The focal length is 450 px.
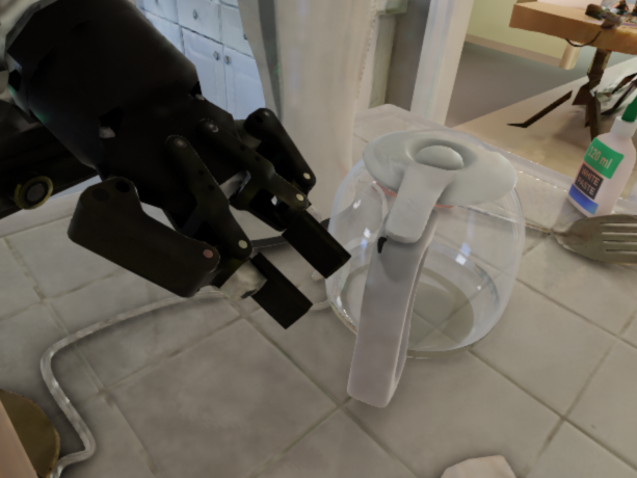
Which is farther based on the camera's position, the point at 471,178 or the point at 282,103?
the point at 282,103

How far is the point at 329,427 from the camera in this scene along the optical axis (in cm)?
29.4

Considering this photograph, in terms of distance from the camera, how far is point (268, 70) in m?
0.352

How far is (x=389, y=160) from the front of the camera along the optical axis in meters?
0.296

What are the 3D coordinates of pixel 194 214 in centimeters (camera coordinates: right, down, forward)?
(-5.8, -1.2, 21.8)

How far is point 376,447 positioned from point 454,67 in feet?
6.129

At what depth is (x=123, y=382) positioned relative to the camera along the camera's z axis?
317mm

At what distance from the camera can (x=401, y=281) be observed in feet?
0.764

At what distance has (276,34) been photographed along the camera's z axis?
1.053 ft

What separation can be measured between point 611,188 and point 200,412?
0.482 metres

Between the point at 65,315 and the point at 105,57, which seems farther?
the point at 65,315

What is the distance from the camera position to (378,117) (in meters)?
0.739

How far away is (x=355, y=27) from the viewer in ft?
1.164

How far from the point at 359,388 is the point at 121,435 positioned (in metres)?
0.152

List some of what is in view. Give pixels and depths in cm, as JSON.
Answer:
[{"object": "slotted turner", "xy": [592, 232], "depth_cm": 47.1}, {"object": "glue bottle", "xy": [585, 195], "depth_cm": 51.9}, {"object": "glass coffee carafe", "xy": [435, 186], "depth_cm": 26.7}]

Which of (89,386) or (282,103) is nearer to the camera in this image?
(89,386)

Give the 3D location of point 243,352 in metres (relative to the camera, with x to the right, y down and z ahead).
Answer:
(-0.055, 0.085, 0.341)
